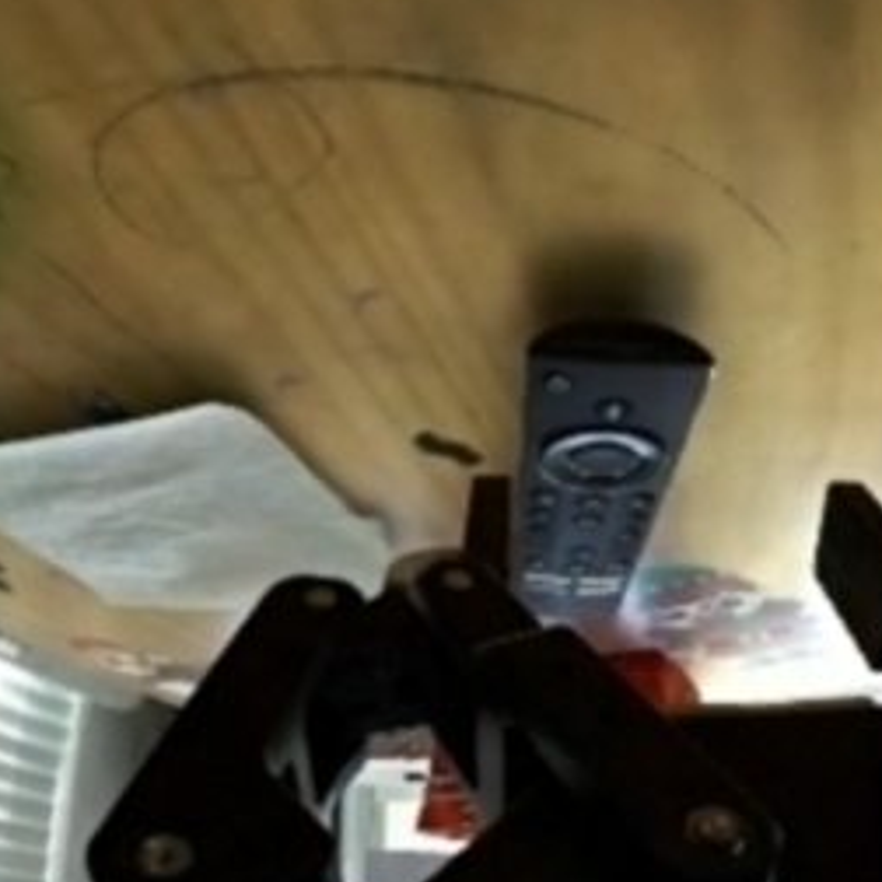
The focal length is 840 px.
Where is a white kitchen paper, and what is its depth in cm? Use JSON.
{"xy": [106, 509], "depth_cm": 25.5}
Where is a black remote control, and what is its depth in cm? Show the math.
Pixel: (575, 470)
Opposite edges: (518, 462), (671, 473)
Size in pixels = √((671 − 518)² + (473 − 462)²) = 153 px
Real size ≈ 3.7 cm
Depth = focal length × real size / size in pixels = 840 × 3.7 / 153 = 20.3 cm
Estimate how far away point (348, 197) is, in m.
0.145
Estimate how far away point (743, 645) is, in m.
0.387
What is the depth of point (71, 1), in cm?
10.5
